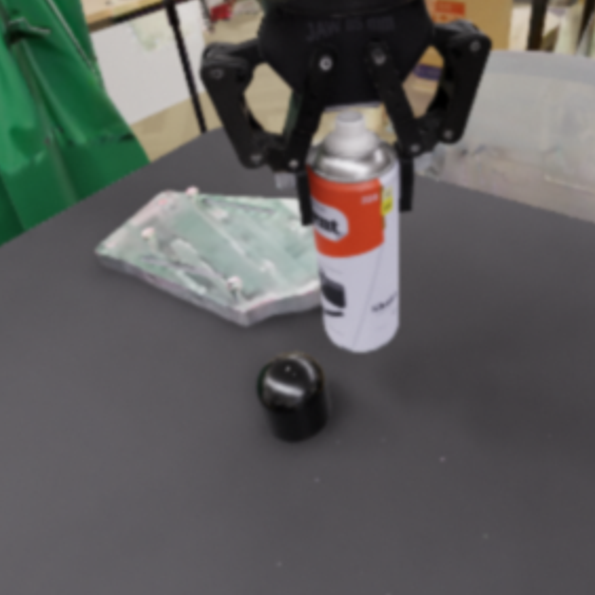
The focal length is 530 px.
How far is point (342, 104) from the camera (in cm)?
26.5
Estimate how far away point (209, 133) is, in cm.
83.0
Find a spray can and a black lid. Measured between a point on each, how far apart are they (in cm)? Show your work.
Spray can: pixel (359, 264), depth ≈ 31.3 cm
Black lid: pixel (283, 385), depth ≈ 38.1 cm
Difference in the image plane ≈ 10.7 cm
Depth difference = 38.1 - 31.3 = 6.8 cm
Distance = √(difference in the image plane² + depth difference²) = √(10.7² + 6.8²) = 12.7 cm
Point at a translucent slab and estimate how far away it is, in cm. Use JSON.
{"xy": [275, 262], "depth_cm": 53.9}
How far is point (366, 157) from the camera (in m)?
0.28
